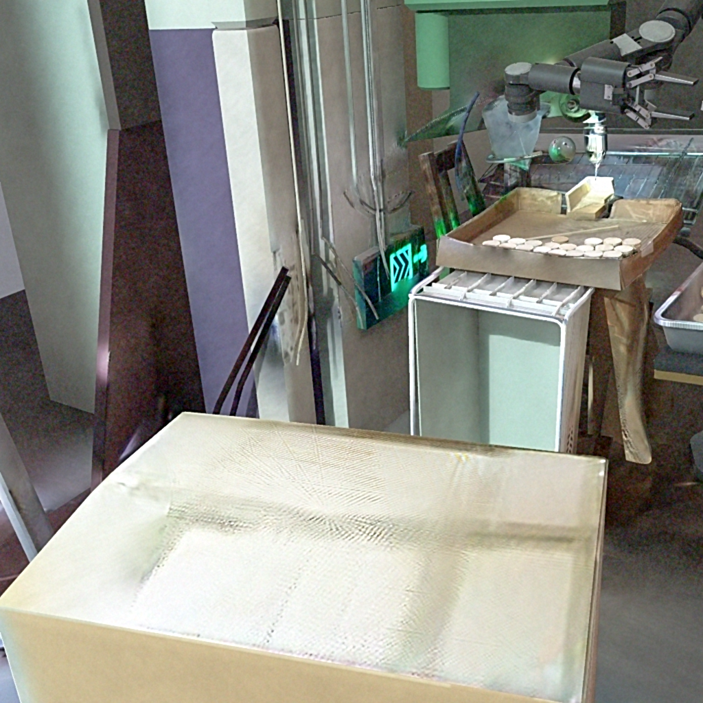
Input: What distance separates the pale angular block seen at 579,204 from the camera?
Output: 2.11 m.
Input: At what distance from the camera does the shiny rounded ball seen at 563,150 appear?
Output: 1.94 m.
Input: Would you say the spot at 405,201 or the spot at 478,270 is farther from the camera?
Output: The spot at 405,201.
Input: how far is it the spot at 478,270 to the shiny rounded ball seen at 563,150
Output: 0.35 m.
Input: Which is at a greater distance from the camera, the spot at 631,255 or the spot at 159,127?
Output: The spot at 159,127.
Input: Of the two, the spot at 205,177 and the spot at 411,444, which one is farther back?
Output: The spot at 205,177.
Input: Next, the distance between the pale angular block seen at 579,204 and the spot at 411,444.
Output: 1.12 m.
